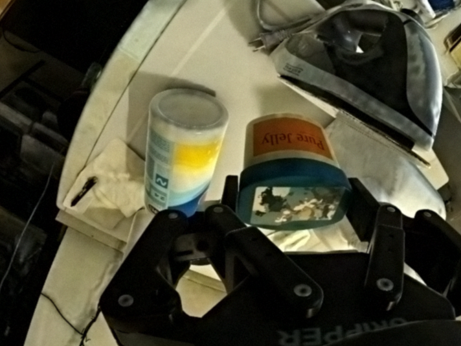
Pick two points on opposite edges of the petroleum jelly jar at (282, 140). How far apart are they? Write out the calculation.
True span: about 5.6 cm
Endpoints: (244, 141), (328, 140)
Span in pixels = sqrt((328 - 244)^2 + (141 - 140)^2) = 84 px
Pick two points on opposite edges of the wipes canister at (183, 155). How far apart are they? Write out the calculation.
True span: about 10.3 cm
Endpoints: (145, 153), (217, 158)
Span in pixels = sqrt((217 - 145)^2 + (158 - 153)^2) = 72 px
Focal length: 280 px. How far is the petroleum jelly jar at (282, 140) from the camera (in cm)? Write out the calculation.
Distance from the camera = focal length * true span / span in pixels = 280 * 5.6 / 84 = 18.7 cm
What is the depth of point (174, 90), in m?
0.391
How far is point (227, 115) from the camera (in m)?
0.374
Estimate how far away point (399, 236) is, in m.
0.090
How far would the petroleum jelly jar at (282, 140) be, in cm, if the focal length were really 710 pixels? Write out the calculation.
Distance from the camera = focal length * true span / span in pixels = 710 * 5.6 / 84 = 47.3 cm
